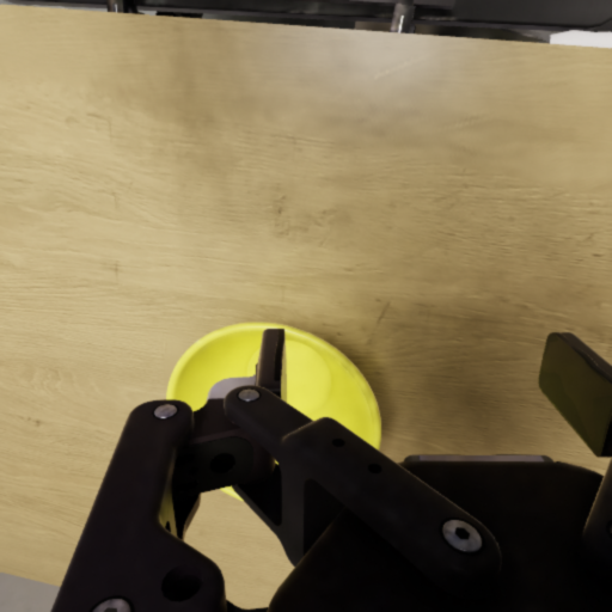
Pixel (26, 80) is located 0.382 m from the end effector's fingertips.
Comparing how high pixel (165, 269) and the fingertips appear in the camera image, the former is higher.
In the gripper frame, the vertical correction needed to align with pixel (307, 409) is 0.181 m down.
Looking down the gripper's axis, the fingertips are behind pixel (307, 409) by 0.217 m.
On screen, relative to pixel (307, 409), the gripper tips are higher.
